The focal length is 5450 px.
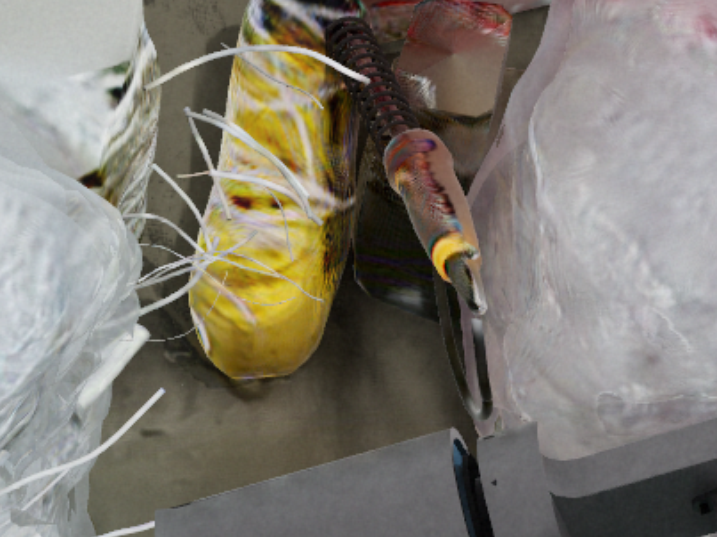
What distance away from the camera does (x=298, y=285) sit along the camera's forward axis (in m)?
2.14

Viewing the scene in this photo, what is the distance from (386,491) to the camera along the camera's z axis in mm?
1622

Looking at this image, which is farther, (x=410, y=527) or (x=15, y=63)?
(x=15, y=63)

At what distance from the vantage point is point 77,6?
2170 mm

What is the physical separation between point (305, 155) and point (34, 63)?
0.13 metres

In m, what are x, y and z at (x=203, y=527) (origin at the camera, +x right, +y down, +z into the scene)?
(-0.046, 0.078, 1.634)

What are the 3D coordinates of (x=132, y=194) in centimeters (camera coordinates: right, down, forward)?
(-9.2, -3.0, 221.0)

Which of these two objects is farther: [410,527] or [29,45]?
[29,45]

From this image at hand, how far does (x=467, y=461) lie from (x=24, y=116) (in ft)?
1.77

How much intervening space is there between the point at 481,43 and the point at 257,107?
0.10 metres

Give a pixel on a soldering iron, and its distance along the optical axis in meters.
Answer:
(433, 191), 2.110 meters

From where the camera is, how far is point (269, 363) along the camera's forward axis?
220.4 centimetres

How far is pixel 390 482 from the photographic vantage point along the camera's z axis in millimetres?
1624

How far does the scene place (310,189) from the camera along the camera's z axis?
222.3 centimetres

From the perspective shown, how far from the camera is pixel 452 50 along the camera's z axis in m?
2.24

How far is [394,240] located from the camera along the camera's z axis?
2.25 m

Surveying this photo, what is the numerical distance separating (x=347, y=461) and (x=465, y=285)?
1.409ft
